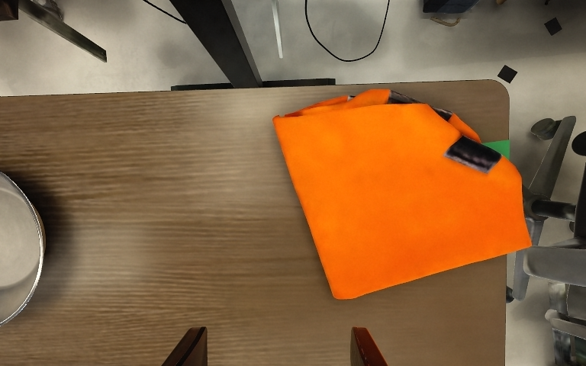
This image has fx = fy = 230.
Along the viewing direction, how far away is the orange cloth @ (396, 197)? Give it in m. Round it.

About 0.17 meters.

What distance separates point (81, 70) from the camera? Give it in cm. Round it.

About 88 centimeters.

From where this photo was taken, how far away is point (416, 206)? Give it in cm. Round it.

About 18 centimeters.

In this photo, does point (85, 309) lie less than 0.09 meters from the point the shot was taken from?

Nope.

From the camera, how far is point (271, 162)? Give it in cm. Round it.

About 19 centimeters.

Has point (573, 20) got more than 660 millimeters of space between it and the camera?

Yep.

